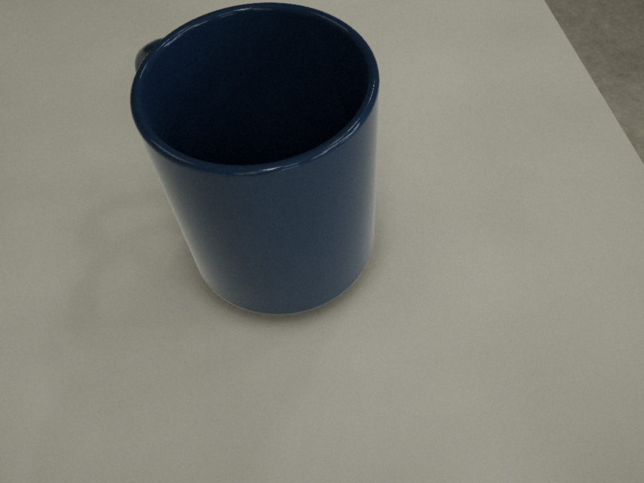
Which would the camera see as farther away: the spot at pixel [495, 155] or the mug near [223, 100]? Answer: The spot at pixel [495, 155] is further away.
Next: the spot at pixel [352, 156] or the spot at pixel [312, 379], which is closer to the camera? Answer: The spot at pixel [352, 156] sits closer.
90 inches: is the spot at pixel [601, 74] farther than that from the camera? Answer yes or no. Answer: no
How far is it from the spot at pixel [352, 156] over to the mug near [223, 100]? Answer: 3.1 inches
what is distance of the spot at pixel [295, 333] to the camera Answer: Roughly 9.6 inches from the viewpoint.
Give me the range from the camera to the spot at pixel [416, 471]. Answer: The depth is 8.3 inches.
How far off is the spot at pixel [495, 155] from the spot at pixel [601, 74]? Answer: Straight line: 48.7 inches.
